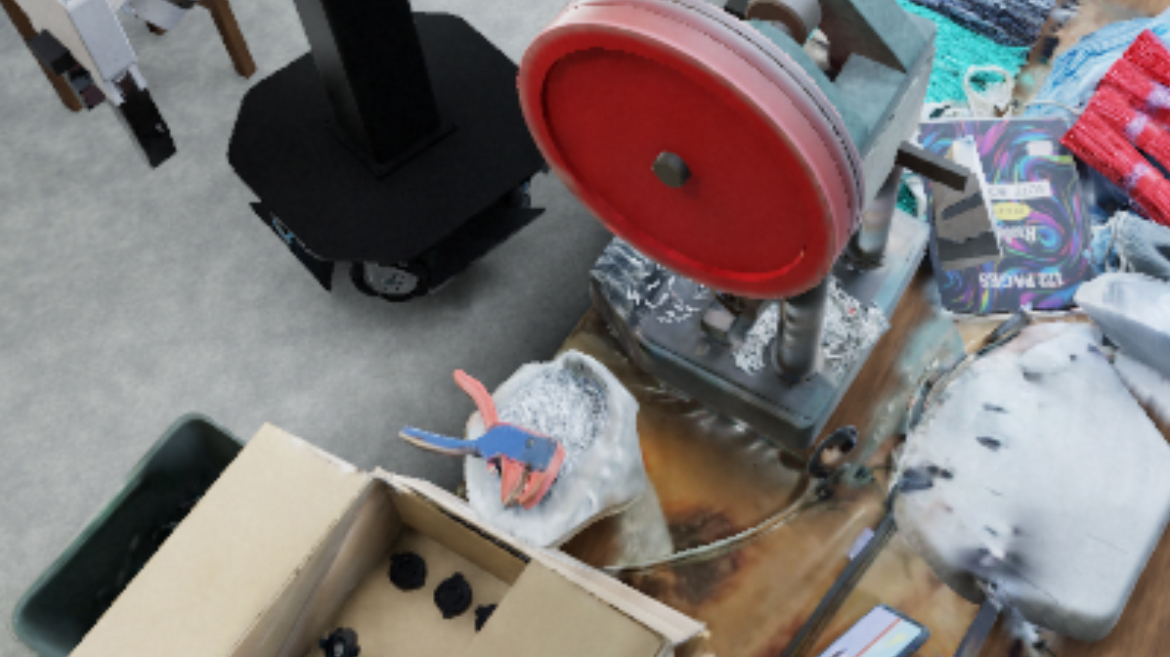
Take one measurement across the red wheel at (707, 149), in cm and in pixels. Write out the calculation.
True size ≈ 27.4 cm
Opposite edges: (551, 20), (836, 257)
Size in the image = √((836 - 551)² + (257 - 20)²) = 371 px
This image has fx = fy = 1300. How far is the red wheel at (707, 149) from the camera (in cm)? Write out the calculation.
Distance from the camera = focal length · true size / size in the image = 1300 · 27.4 / 371 = 96.0 cm
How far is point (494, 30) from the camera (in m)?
2.857
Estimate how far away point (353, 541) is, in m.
1.217
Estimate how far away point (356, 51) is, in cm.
206.5
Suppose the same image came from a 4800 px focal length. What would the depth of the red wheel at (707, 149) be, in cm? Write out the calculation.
Distance from the camera = focal length · true size / size in the image = 4800 · 27.4 / 371 = 354.5 cm
